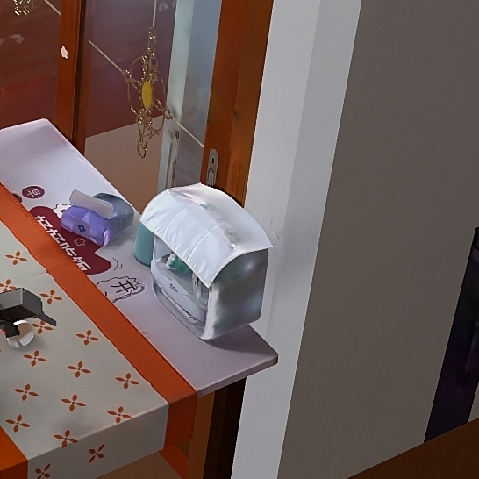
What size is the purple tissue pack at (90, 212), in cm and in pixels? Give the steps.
Actual size ~ 16.6 cm
Edges: (70, 202), (125, 229)
Size in pixels = sqrt((125 - 70)**2 + (229 - 202)**2) = 61 px
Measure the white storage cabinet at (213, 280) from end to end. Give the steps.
Actual size ~ 39.2 cm
Edges: (197, 183), (223, 334)
Size in pixels = sqrt((223 - 197)**2 + (334 - 183)**2) = 153 px
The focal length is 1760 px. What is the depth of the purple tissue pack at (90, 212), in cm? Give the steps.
Distance = focal length * actual size / size in pixels = 1760 * 16.6 / 61 = 479.0 cm
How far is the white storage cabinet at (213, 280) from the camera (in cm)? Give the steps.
Distance = focal length * actual size / size in pixels = 1760 * 39.2 / 153 = 450.9 cm
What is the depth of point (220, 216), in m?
4.349
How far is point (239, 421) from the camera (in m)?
4.620
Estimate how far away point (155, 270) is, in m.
4.487
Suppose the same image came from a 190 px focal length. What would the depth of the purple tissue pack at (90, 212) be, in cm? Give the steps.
Distance = focal length * actual size / size in pixels = 190 * 16.6 / 61 = 51.7 cm
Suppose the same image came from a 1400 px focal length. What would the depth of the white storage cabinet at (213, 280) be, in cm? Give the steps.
Distance = focal length * actual size / size in pixels = 1400 * 39.2 / 153 = 358.7 cm
